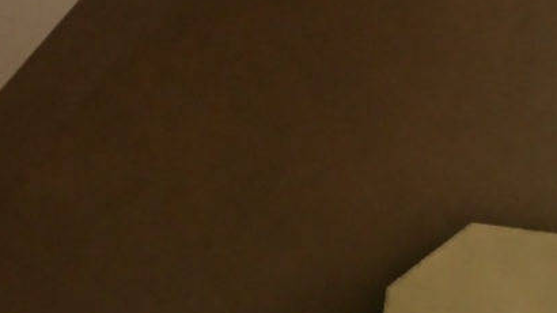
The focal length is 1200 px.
- camera depth of pixel (466,91) (centimeters): 11.6
- pixel (152,187) distance from viewpoint (centimeters): 11.6
- estimated 3D distance, pixel (313,285) to pixel (527,211) (centimeters): 2.1
- pixel (527,211) distance from lens (centimeters): 11.2
- 3D dist pixel (440,236) to pixel (152,187) (centimeters): 2.8
- pixel (53,185) range from camera (centimeters): 11.8
